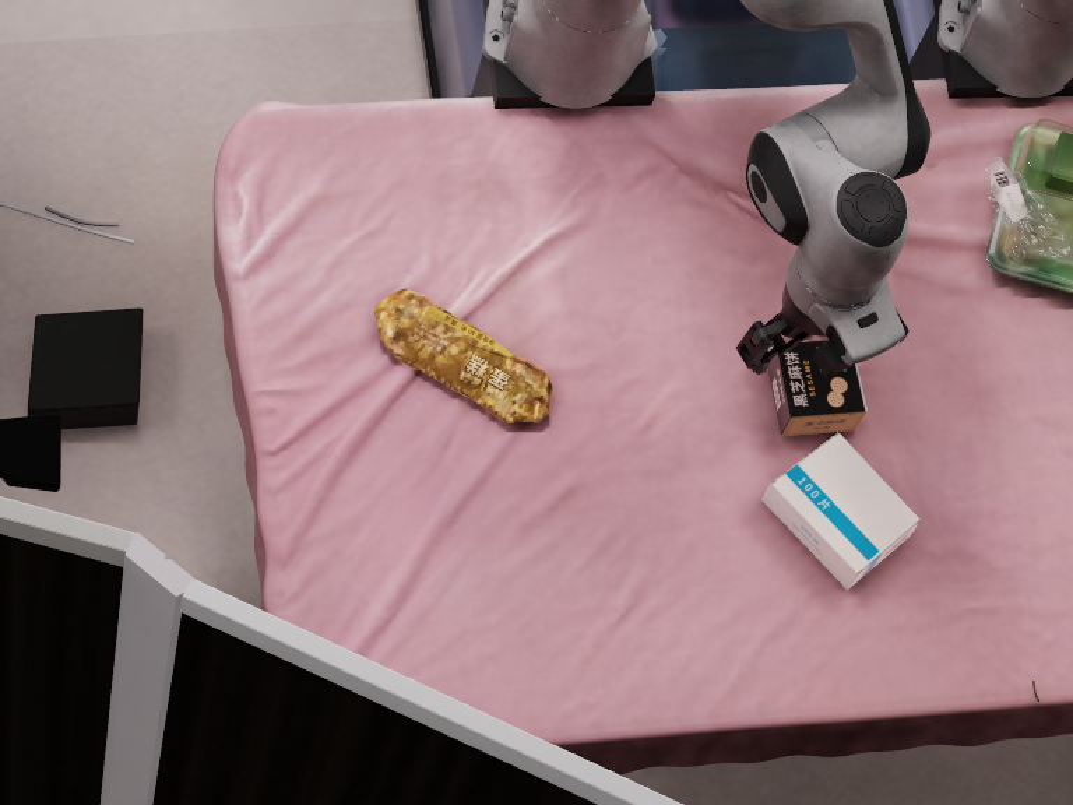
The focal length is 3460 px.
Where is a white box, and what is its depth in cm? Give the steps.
Position in the image: (823, 496)
Opposite edges: (797, 463), (885, 557)
Apparent size = sqrt((885 - 797)^2 + (557 - 463)^2) = 129 px
Real size ≈ 13.0 cm
Distance = focal length * real size / apparent size = 3460 * 13.0 / 129 = 348.7 cm
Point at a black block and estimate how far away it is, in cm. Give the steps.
Position in the image: (78, 383)
Opposite edges: (82, 427), (87, 311)
Apparent size = sqrt((87 - 82)^2 + (427 - 311)^2) = 116 px
Real size ≈ 14.1 cm
Distance = focal length * real size / apparent size = 3460 * 14.1 / 116 = 420.6 cm
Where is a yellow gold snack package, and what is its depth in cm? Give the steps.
Position in the image: (500, 376)
Opposite edges: (376, 306), (549, 412)
Apparent size = sqrt((549 - 376)^2 + (412 - 306)^2) = 203 px
Real size ≈ 20.9 cm
Distance = focal length * real size / apparent size = 3460 * 20.9 / 203 = 356.2 cm
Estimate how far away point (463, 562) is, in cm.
347.7
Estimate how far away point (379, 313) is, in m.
3.548
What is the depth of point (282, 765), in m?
2.601
